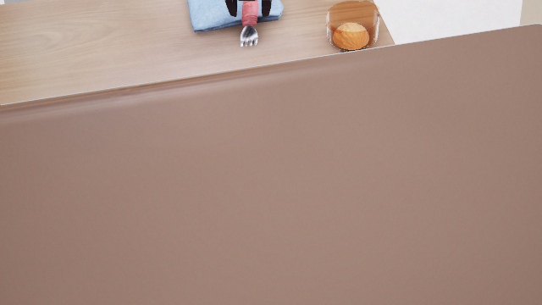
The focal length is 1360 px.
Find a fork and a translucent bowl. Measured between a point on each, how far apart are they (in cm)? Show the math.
Fork: pixel (250, 8), depth ≈ 216.9 cm
Translucent bowl: pixel (342, 15), depth ≈ 216.8 cm
Offset across the image ≈ 14.8 cm
Depth offset = 216.9 - 216.8 = 0.1 cm
Total distance = sqrt(offset across the image^2 + depth offset^2) = sqrt(14.8^2 + 0.1^2) = 14.8 cm
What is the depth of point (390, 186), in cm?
173.8
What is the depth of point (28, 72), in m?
2.101
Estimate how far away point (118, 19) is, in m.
2.200
